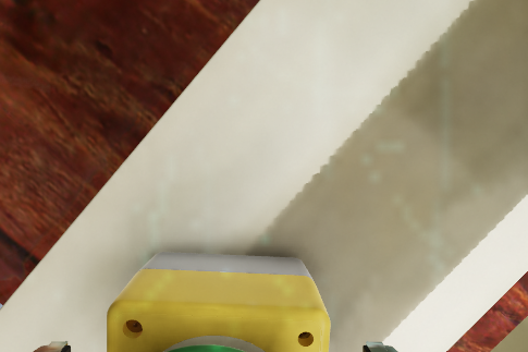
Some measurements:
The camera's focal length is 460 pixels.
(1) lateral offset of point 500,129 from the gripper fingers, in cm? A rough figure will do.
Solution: Estimate: 12 centimetres right.
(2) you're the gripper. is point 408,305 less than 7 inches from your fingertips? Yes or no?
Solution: Yes.
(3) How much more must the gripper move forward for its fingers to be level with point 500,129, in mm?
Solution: Approx. 43 millimetres.
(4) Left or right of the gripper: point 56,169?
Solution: Left, that's it.
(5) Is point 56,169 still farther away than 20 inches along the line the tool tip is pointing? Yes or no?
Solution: No.
